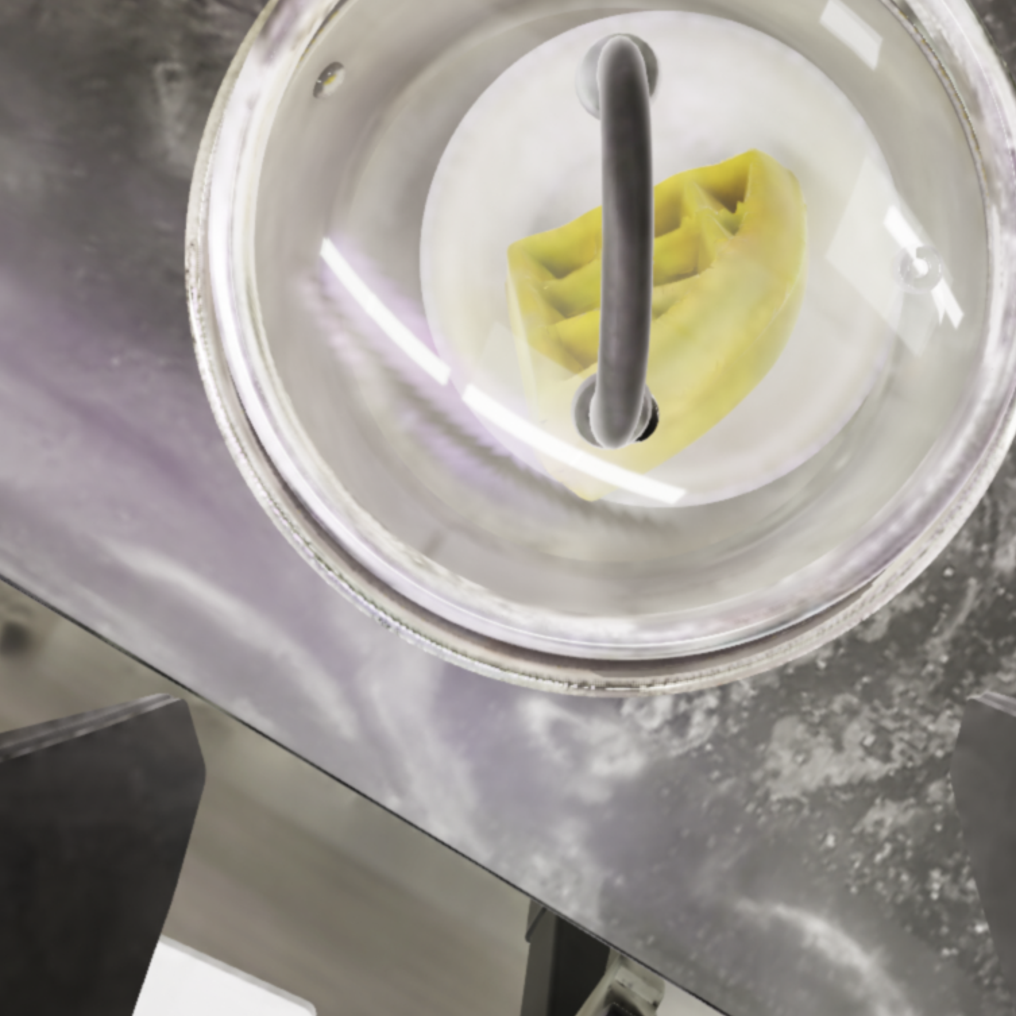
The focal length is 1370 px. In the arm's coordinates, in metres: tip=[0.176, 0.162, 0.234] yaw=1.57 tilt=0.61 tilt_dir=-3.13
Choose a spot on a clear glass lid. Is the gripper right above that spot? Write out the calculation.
Clear glass lid: at (754, 131)
Where the gripper would land: (595, 540)
Error right in the image ≈ 0.031 m
Error up in the image ≈ 0.079 m
Image right, in the arm's axes = (cos(yaw), sin(yaw)) = (cos(1.57), sin(1.57)) = (0.001, 1.000)
Image up, in the arm's axes = (-sin(yaw), cos(yaw)) = (-1.000, 0.001)
Move = error right × image right + error up × image up = 0.031 × (0.001, 1.000) + 0.079 × (-1.000, 0.001) = (-0.079, 0.031) m
New position = tip + move = (0.176, 0.162) + (-0.079, 0.031) = (0.097, 0.193) m
Distance to move = √((-0.079)² + 0.031²) = 0.085 m
Lined up (within 0.02 m)? 0.085 ≥ 0.02, so no
